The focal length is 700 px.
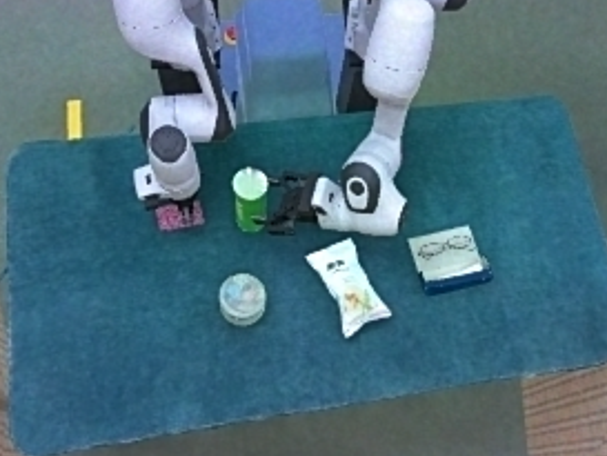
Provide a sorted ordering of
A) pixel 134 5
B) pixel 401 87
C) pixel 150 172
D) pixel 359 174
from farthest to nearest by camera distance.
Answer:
1. pixel 150 172
2. pixel 359 174
3. pixel 401 87
4. pixel 134 5

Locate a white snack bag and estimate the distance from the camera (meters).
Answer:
(354,285), 1.567 meters

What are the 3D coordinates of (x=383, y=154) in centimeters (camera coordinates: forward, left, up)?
(139.8, -16.1, 14.7)

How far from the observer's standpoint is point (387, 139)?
1430mm

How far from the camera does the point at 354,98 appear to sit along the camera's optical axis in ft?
6.425

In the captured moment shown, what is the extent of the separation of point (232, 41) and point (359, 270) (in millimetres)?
1064

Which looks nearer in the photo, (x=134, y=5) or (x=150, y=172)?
(x=134, y=5)

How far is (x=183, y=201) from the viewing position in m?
1.500

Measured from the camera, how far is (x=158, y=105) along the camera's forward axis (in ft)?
4.530

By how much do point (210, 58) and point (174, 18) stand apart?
0.113 meters

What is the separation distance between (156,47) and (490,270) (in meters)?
0.894

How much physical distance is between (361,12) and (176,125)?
2.193ft

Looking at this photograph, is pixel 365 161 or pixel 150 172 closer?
pixel 365 161

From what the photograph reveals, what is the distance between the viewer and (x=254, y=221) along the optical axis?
1.530m

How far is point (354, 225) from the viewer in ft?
4.711

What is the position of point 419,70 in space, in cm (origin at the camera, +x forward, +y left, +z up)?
(121.8, -20.2, 27.6)

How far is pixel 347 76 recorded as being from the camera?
1.954 meters

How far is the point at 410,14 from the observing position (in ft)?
3.800
